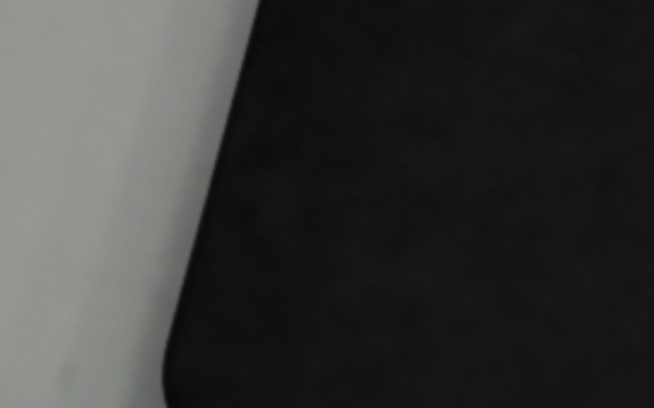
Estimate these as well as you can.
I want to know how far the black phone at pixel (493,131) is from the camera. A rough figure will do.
Roughly 20 cm.
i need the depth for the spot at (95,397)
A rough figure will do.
Roughly 21 cm.
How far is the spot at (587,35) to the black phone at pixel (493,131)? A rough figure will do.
Roughly 2 cm.
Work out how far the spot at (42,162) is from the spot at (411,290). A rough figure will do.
Roughly 8 cm.
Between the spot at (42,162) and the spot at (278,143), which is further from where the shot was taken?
The spot at (42,162).
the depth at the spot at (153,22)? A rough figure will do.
Roughly 24 cm.
